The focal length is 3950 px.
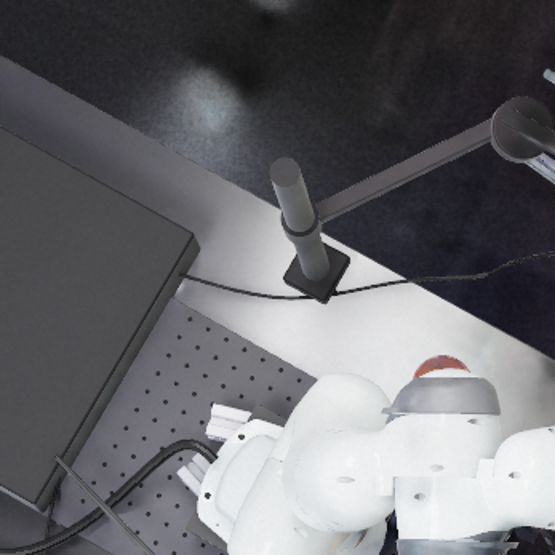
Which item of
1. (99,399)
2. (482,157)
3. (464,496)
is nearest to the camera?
(464,496)

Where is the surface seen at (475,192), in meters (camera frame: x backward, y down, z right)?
(-5.530, -0.119, 0.278)

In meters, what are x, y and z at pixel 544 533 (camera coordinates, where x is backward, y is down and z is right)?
(-4.722, 0.306, 0.320)

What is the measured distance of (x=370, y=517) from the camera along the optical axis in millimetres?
4026

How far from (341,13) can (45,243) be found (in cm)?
101.9

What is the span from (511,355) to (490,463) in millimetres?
774

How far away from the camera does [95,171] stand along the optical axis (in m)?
4.809

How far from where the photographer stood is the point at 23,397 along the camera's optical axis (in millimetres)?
4669

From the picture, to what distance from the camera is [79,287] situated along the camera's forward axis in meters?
4.690

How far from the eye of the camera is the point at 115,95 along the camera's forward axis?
5.594 meters

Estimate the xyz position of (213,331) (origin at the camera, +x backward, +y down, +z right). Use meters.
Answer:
(-4.744, 0.065, -0.077)

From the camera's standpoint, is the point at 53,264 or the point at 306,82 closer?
the point at 53,264

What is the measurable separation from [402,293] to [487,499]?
81.9 centimetres

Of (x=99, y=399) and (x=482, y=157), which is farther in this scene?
(x=482, y=157)

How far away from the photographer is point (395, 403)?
4009 mm

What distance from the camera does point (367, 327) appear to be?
15.562ft

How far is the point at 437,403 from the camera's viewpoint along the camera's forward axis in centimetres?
396.8

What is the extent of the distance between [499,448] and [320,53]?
5.595 feet

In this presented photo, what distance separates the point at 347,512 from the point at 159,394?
0.752 metres

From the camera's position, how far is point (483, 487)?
12.985 ft

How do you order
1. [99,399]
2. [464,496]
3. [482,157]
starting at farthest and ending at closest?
[482,157], [99,399], [464,496]

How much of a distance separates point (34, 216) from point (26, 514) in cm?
35.7
